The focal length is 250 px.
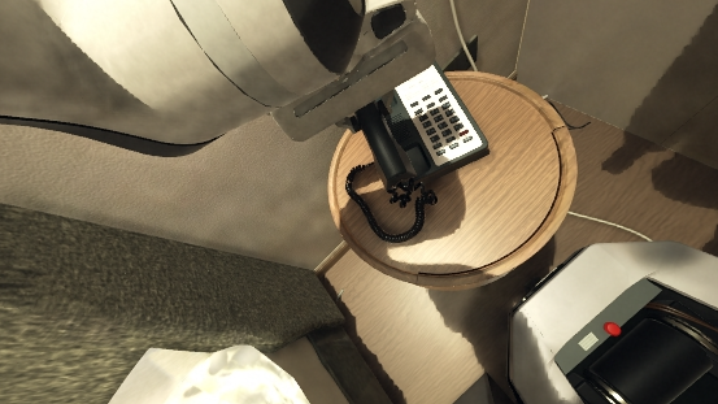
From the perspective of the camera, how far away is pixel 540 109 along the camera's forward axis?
395mm

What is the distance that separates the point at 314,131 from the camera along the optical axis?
33.0 cm

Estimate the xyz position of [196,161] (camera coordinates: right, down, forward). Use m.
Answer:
(-0.285, -0.071, 0.450)

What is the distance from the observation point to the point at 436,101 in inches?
16.89

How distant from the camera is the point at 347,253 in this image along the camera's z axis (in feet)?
3.394

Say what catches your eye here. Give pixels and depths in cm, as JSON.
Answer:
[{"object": "black phone handset", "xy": [374, 131], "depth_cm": 34.3}, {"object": "black coiled phone cord", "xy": [352, 192], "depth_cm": 46.2}]

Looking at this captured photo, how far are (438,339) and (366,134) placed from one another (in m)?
0.746

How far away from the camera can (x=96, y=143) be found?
35.1 cm

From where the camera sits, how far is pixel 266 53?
0.118 m

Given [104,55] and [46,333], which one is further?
[46,333]

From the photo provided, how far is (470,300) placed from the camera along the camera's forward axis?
32.03 inches

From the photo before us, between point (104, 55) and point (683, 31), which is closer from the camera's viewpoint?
point (104, 55)

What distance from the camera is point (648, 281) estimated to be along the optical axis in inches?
19.48

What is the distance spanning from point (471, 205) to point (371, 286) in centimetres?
65.2

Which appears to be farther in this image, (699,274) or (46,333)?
(699,274)

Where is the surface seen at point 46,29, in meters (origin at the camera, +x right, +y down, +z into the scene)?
(-0.140, -0.077, 0.115)

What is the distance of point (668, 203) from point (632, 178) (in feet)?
0.330

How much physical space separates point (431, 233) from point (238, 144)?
38.2 centimetres
